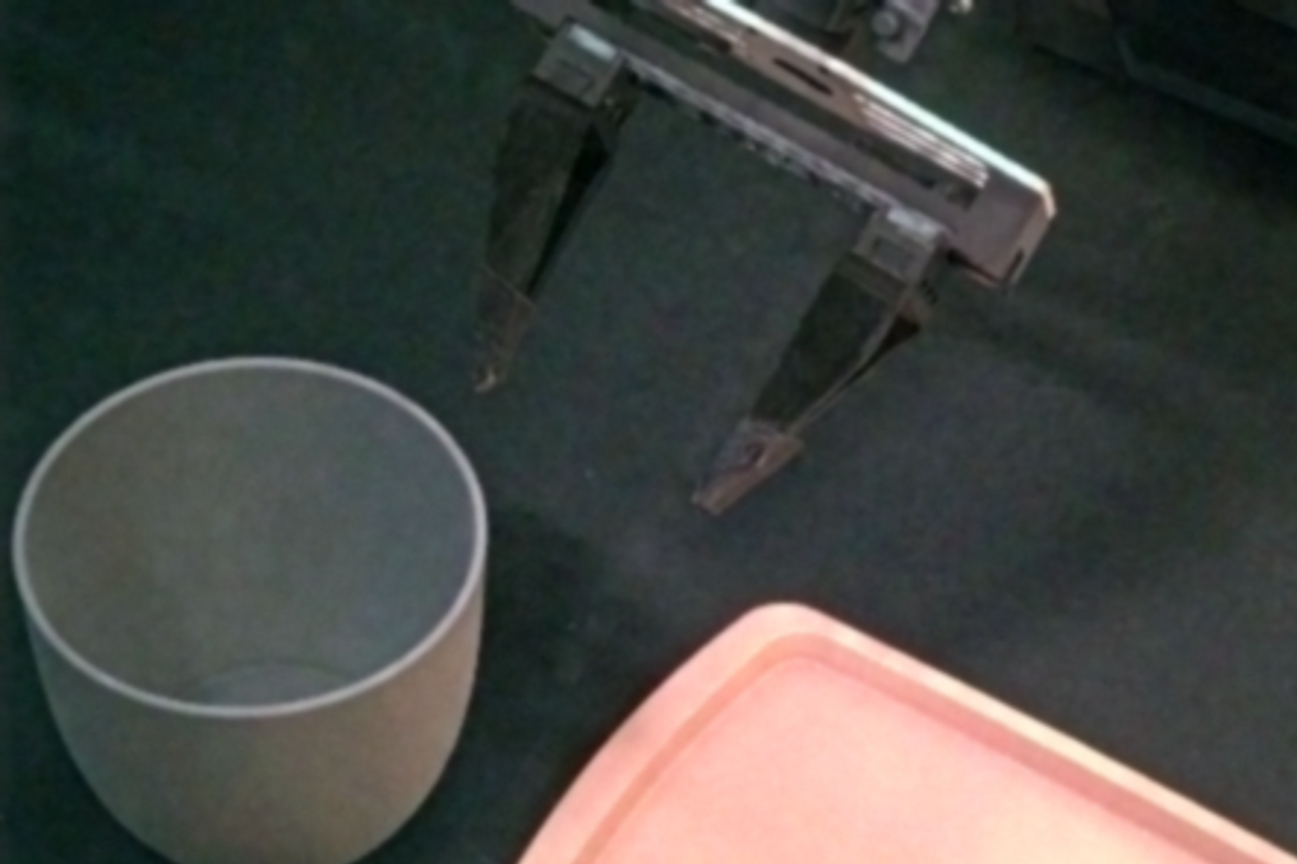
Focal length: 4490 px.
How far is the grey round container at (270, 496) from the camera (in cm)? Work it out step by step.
True span ≈ 11.6 cm
Opposite edges: (27, 620), (479, 620)
Span in the image = 479 - 27 = 452 px
Depth = focal length * true span / span in the image = 4490 * 11.6 / 452 = 115.2 cm
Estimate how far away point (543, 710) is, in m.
1.289
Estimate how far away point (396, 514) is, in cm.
124.4
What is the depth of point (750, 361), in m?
1.378
